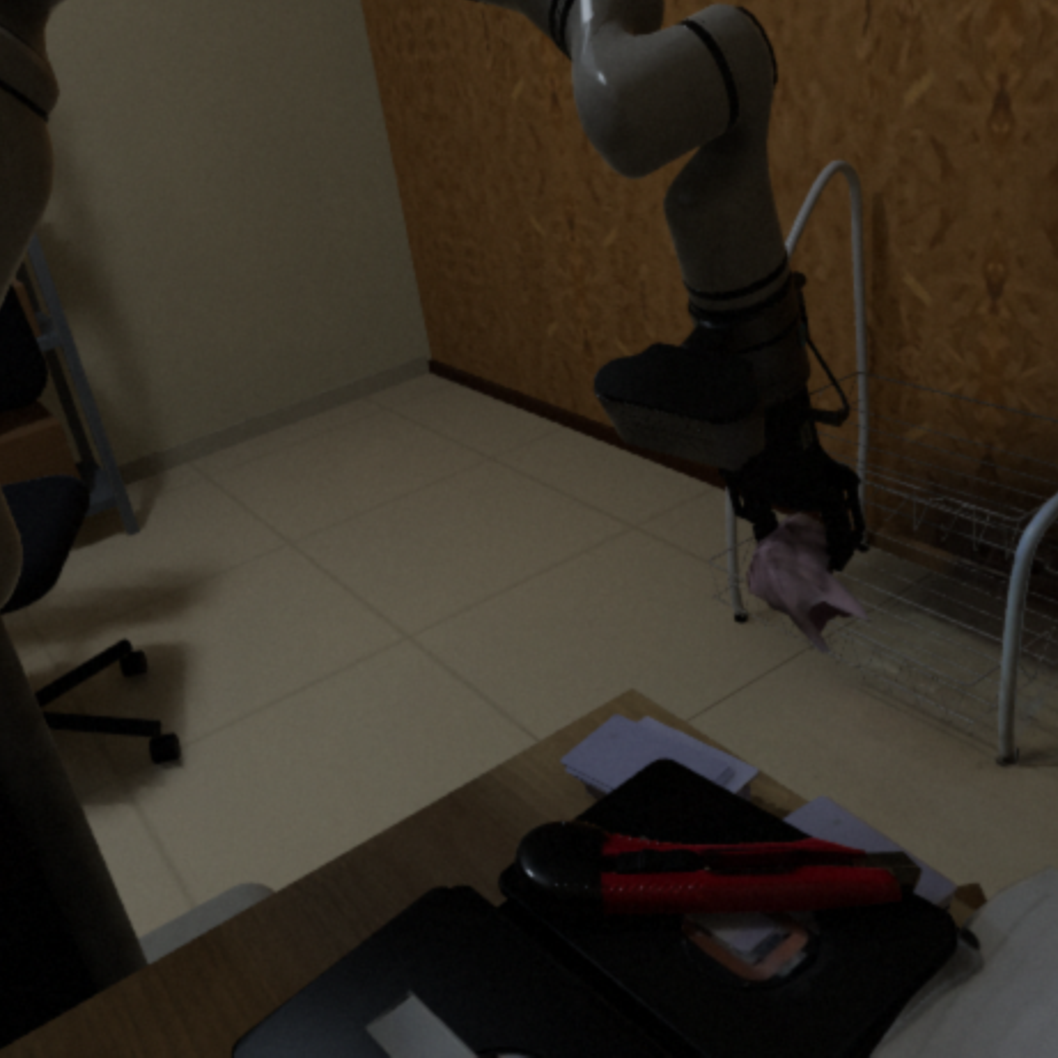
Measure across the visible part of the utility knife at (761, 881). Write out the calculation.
True span ≈ 15.1 cm
Opposite edges: (514, 863), (912, 892)
Span in the image = √((912 - 514)² + (892 - 863)²) = 399 px
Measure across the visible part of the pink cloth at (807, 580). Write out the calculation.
True span ≈ 7.6 cm
Opposite edges: (764, 537), (844, 617)
Span in the image = √((844 - 764)² + (617 - 537)²) = 113 px
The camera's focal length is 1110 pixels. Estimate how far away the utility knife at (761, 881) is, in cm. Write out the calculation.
Distance = focal length × true span / span in the image = 1110 × 15.1 / 399 = 42.0 cm
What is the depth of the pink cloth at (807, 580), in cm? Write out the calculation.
Distance = focal length × true span / span in the image = 1110 × 7.6 / 113 = 74.7 cm
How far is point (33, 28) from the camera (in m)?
0.55
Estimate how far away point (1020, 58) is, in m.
1.67
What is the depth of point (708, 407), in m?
0.56
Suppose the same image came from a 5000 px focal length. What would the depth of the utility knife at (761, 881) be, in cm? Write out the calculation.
Distance = focal length × true span / span in the image = 5000 × 15.1 / 399 = 189.2 cm
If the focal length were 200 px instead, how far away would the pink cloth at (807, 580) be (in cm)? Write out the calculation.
Distance = focal length × true span / span in the image = 200 × 7.6 / 113 = 13.5 cm
